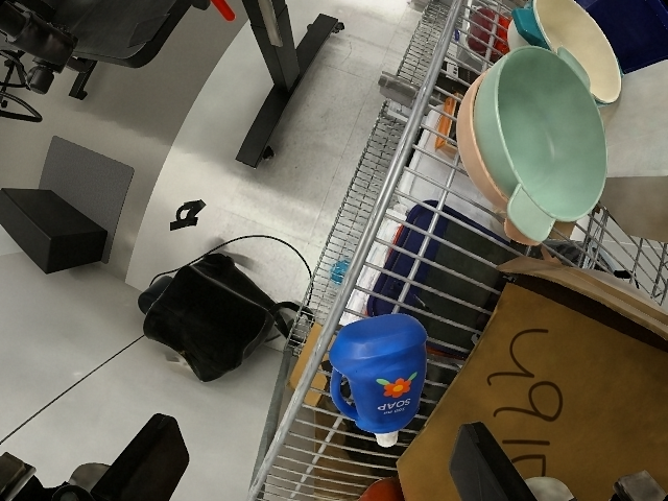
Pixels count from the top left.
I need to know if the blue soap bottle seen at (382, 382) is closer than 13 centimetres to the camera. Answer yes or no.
No.
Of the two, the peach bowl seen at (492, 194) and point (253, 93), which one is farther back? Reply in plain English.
I think point (253, 93).
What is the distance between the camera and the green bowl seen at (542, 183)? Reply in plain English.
18.2 centimetres, roughly.
